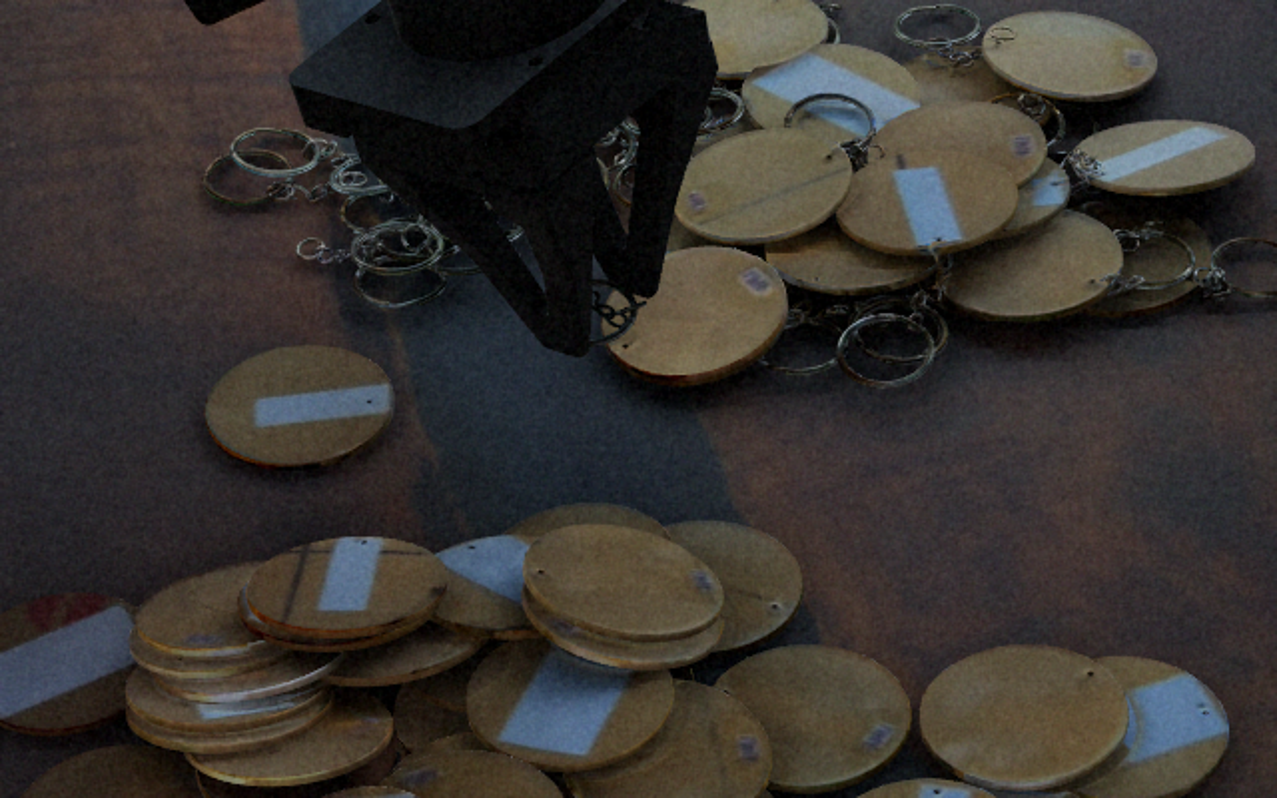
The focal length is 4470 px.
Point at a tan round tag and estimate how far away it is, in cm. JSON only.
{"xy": [286, 421], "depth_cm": 119.1}
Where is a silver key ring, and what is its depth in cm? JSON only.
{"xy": [629, 322], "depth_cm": 117.7}
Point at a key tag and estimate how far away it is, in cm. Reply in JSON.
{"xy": [910, 206], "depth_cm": 123.5}
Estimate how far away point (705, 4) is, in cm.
133.5
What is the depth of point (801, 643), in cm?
111.9
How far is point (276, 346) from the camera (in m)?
1.222
